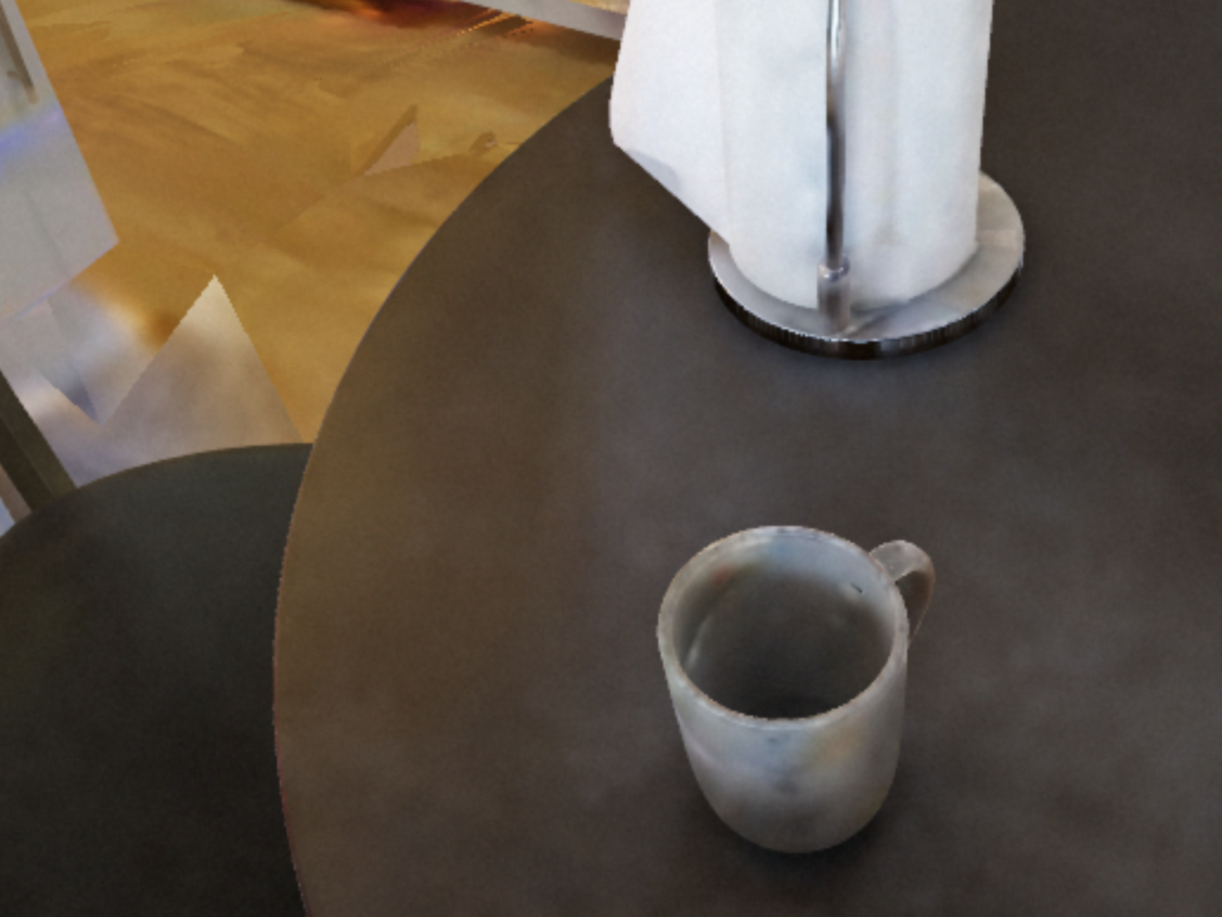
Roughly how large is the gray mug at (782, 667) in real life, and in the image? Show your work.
Actual span ≈ 12.0 cm
Endpoints: (747, 838), (811, 528)
Span in pixels = √((811 - 747)² + (838 - 528)²) = 317 px
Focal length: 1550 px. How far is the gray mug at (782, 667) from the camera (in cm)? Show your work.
Depth = focal length × actual span / span in pixels = 1550 × 12.0 / 317 = 58.7 cm
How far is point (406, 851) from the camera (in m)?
0.627
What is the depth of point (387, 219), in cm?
215.6
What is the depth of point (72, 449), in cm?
190.7
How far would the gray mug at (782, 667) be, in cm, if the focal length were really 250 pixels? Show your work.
Depth = focal length × actual span / span in pixels = 250 × 12.0 / 317 = 9.5 cm
